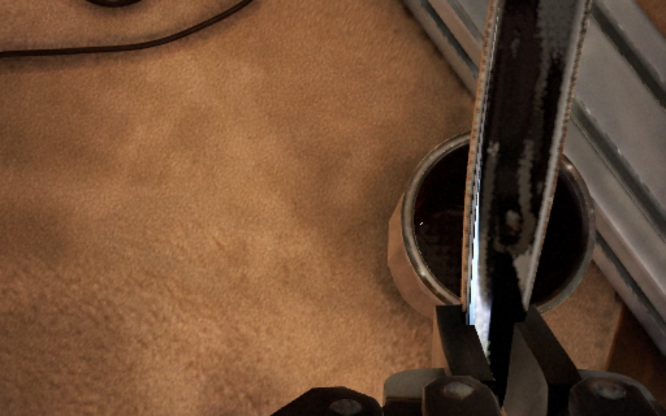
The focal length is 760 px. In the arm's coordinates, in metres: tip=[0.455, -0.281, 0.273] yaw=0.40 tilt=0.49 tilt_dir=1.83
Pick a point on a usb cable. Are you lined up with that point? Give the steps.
Usb cable: pixel (132, 46)
Where the gripper would land: (374, 369)
Gap right in the image ≈ -0.124 m
Gap up in the image ≈ 0.156 m
Image right, in the arm's axes = (cos(yaw), sin(yaw)) = (cos(0.40), sin(0.40)) = (0.921, 0.389)
Image up, in the arm's axes = (-sin(yaw), cos(yaw)) = (-0.389, 0.921)
Move = gap right × image right + gap up × image up = -0.124 × (0.921, 0.389) + 0.156 × (-0.389, 0.921) = (-0.175, 0.095) m
New position = tip + move = (0.455, -0.281) + (-0.175, 0.095) = (0.280, -0.186) m
Length of the move = √((-0.175)² + 0.095²) = 0.199 m
Lined up (within 0.02 m)? 0.199 ≥ 0.02, so no
